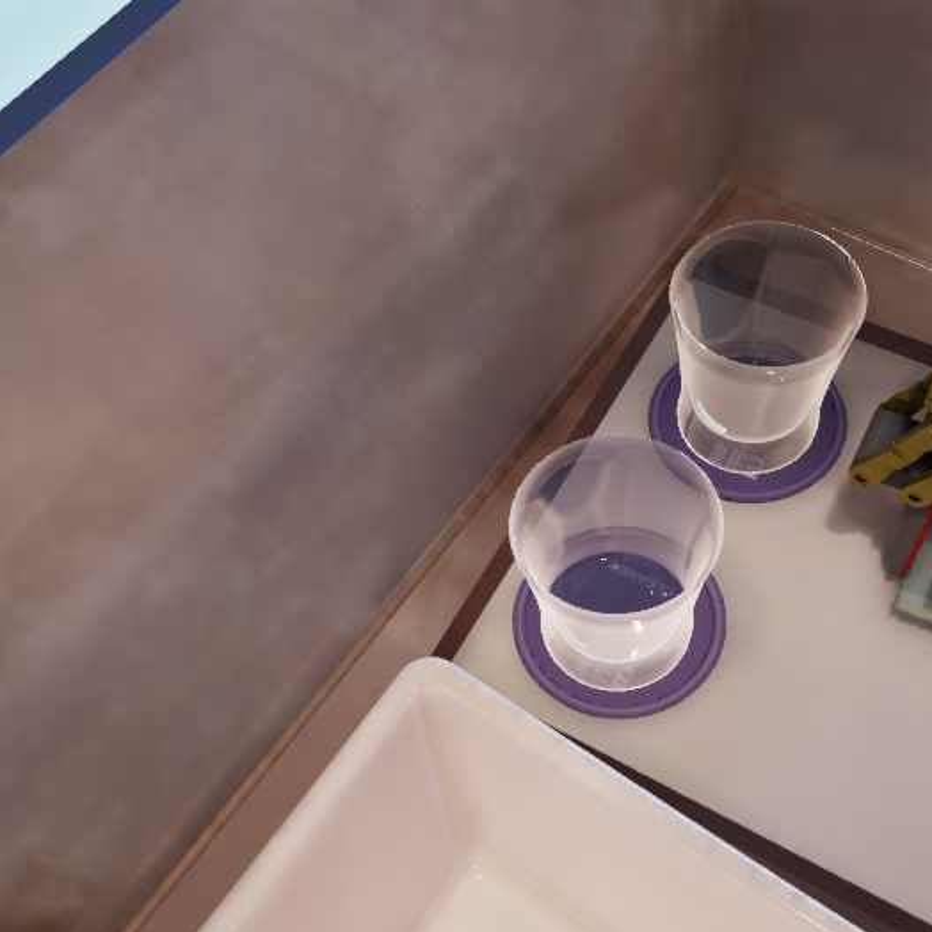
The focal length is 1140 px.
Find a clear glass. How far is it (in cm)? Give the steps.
Pixel: (747, 340)
Endpoints: (762, 222), (779, 467)
Size in pixels = √((779 − 762)² + (467 − 222)²) = 246 px
Actual size ≈ 10.3 cm
Distance from the camera = focal length × actual size ÷ size in pixels = 1140 × 10.3 ÷ 246 = 47.7 cm
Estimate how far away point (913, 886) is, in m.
0.420
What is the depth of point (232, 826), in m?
0.552
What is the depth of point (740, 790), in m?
0.442
